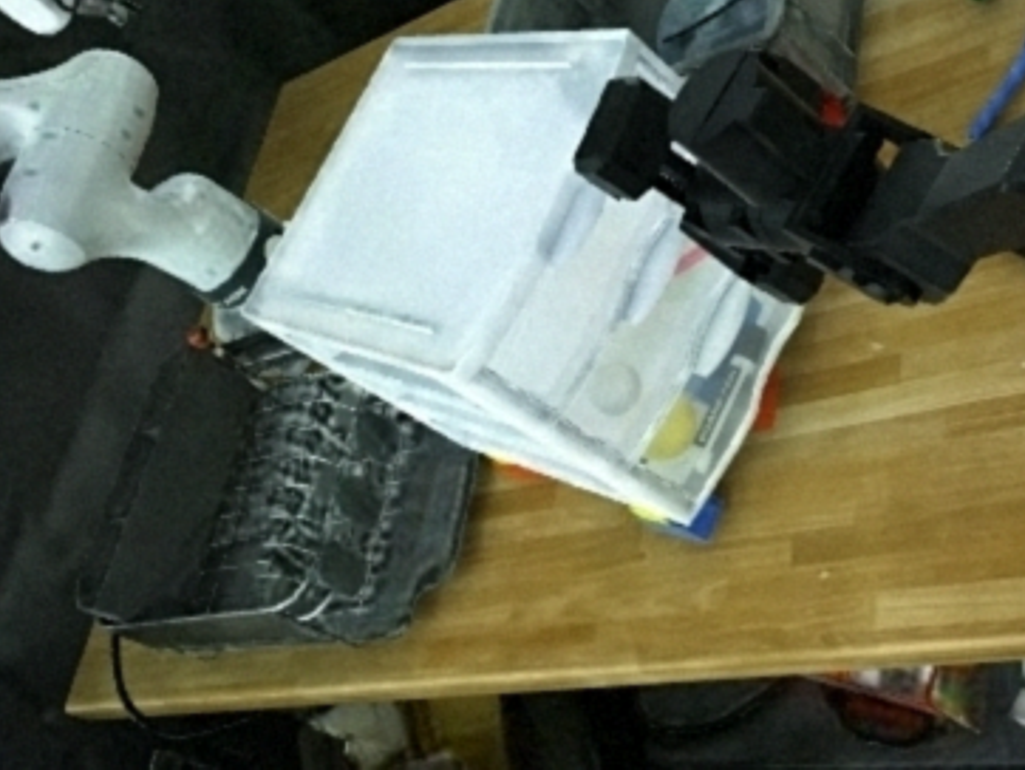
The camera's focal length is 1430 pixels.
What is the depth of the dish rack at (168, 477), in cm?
148.2
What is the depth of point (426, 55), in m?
1.173
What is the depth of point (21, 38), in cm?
184.2
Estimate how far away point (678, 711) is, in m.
1.823
